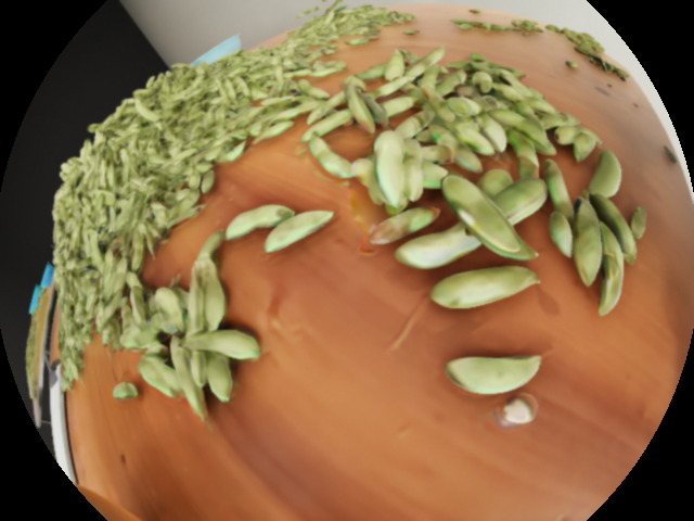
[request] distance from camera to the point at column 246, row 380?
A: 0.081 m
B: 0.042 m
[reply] A
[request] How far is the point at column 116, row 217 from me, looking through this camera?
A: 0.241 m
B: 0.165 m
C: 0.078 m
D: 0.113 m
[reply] B
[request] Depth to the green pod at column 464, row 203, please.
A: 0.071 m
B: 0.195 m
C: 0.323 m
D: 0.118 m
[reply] A
